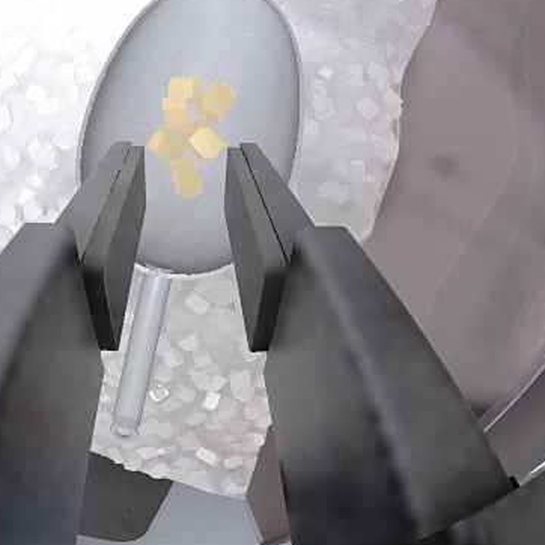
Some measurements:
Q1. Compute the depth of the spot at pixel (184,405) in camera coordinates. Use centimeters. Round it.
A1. 19 centimeters.

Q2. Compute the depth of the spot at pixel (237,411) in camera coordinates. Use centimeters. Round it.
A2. 20 centimeters.

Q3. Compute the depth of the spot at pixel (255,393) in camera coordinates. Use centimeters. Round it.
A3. 20 centimeters.

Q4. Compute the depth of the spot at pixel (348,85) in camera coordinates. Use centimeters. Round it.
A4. 16 centimeters.

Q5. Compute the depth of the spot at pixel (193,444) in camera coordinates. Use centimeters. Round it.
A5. 19 centimeters.

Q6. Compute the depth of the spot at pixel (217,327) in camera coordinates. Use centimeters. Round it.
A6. 18 centimeters.

